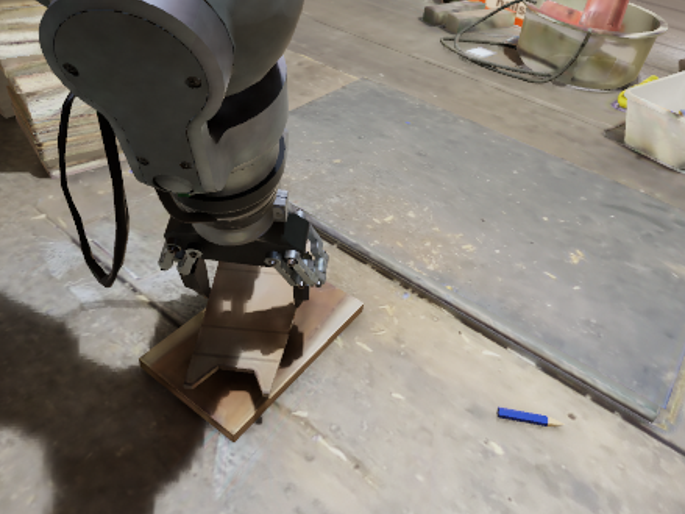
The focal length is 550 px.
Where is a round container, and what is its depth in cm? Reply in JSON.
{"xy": [626, 53], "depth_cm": 94.9}
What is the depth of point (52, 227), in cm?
55.4
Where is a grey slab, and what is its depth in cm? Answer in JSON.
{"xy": [507, 241], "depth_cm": 59.4}
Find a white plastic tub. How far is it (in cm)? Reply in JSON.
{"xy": [671, 144], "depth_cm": 78.0}
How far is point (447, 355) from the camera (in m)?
0.477
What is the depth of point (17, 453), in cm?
37.2
